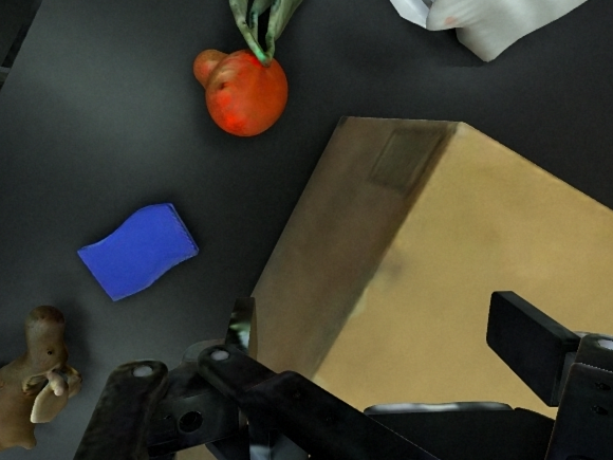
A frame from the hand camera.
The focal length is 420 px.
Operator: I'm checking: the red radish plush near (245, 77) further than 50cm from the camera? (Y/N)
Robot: N
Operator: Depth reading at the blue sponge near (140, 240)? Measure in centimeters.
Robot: The camera is 44.3cm from the blue sponge near (140, 240).
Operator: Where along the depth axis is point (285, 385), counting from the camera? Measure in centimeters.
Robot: The camera is 8.8cm from point (285, 385).
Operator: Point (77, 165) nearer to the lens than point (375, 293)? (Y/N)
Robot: N
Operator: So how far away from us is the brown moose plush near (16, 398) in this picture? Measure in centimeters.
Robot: About 43.5cm from the camera.
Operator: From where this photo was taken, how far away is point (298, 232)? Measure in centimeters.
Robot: Looks like 41.1cm.
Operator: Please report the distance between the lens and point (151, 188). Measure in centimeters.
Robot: 44.9cm from the camera.
